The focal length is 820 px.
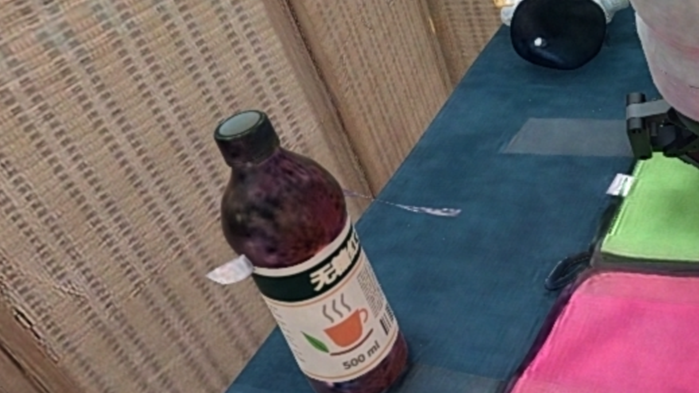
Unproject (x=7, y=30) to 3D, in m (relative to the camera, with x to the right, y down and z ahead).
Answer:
(-0.338, -0.166, 0.897)

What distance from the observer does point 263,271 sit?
45.5 cm

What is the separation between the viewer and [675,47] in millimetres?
348

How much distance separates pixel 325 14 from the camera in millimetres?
1171

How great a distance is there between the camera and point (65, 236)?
987 millimetres

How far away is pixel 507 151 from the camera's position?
68.0 cm

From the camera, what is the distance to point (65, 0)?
3.024ft

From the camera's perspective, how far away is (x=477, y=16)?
1573 mm

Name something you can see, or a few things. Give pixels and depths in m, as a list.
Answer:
- dark brown bottle [360, 357]: 0.486 m
- clear tape [575, 131]: 0.669 m

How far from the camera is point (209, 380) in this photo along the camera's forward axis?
1.155 metres

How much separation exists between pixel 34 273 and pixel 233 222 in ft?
2.004

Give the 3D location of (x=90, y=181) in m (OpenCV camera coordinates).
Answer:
(-0.286, -0.017, 0.987)

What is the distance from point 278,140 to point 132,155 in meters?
0.607

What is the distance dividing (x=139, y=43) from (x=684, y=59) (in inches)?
29.15
